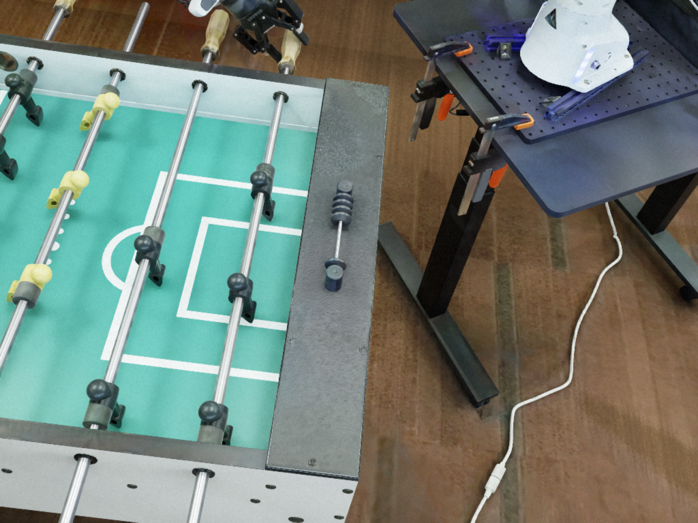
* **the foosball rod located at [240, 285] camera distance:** 3.6 ft
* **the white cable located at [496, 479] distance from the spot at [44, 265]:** 4.0 ft
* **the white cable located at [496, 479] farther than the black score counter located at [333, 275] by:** 2.5 ft
